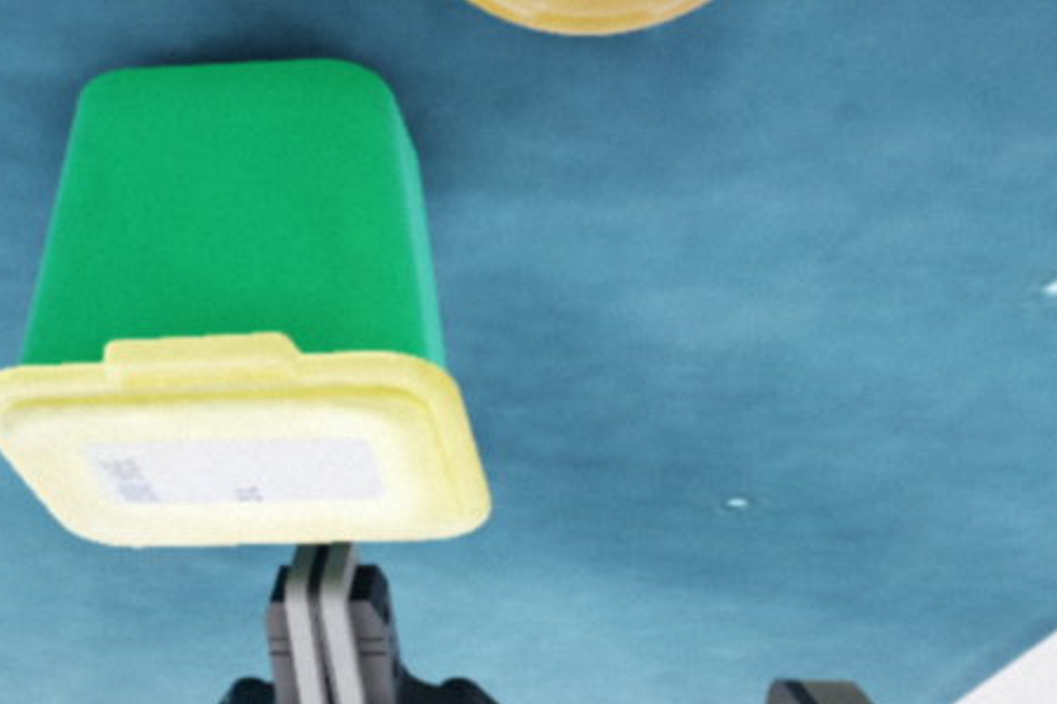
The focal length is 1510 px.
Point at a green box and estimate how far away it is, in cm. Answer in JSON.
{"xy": [318, 349], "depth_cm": 26.3}
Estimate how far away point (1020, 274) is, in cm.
35.1
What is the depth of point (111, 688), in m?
0.647
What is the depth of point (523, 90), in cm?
31.0
